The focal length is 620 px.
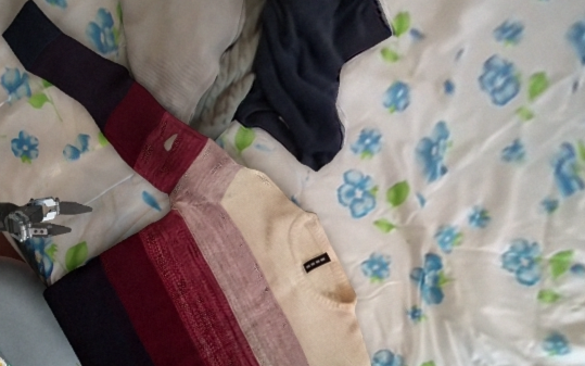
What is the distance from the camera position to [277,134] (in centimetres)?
127.0

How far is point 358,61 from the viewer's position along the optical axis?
1311 millimetres

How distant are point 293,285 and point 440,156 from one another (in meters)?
0.398

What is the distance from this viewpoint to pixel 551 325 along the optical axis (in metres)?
1.372

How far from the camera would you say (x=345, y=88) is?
128.3cm

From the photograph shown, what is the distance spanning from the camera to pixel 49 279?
45.58 inches

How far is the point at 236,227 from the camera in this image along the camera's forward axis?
1.252 m

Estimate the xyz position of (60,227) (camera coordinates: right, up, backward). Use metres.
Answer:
(-0.362, -0.070, -0.938)

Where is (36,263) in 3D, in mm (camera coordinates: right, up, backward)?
(-491, -155, -1151)

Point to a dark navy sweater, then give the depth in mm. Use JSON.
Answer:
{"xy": [350, 17], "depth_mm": 1277}

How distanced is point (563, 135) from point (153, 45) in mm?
881

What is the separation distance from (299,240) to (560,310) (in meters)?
0.561

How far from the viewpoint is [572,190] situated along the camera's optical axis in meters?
1.394

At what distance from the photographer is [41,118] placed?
1.164m

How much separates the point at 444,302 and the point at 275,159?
17.54 inches

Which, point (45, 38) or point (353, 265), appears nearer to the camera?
point (45, 38)

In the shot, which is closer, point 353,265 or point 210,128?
point 210,128
